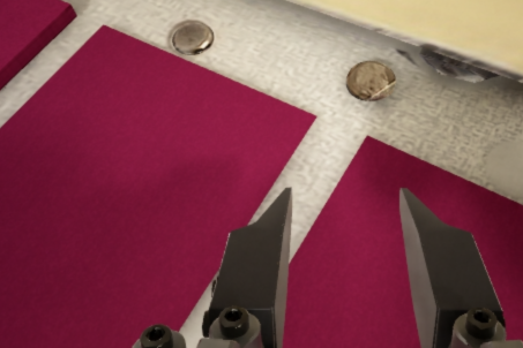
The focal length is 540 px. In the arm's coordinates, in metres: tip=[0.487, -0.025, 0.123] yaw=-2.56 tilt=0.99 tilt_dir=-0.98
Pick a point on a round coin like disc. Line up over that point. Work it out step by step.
Round coin like disc: at (376, 88)
Going straight down, the gripper lands at: (343, 254)
Offset right in the picture ~ 0.016 m
Offset up in the picture ~ 0.078 m
Picture right, in the arm's axes = (cos(yaw), sin(yaw)) = (cos(-2.56), sin(-2.56)) = (-0.836, -0.549)
Picture up, in the arm's axes = (-sin(yaw), cos(yaw)) = (0.549, -0.836)
Move = offset right * picture right + offset up * picture up = 0.016 * (-0.836, -0.549) + 0.078 * (0.549, -0.836) = (0.029, -0.074) m
Goal = tip + move = (0.487, -0.025) + (0.029, -0.074) = (0.516, -0.099) m
Length of the move = sqrt(0.029**2 + (-0.074)**2) = 0.079 m
Lined up before the move (within 0.02 m)? 0.079 >= 0.02, so no
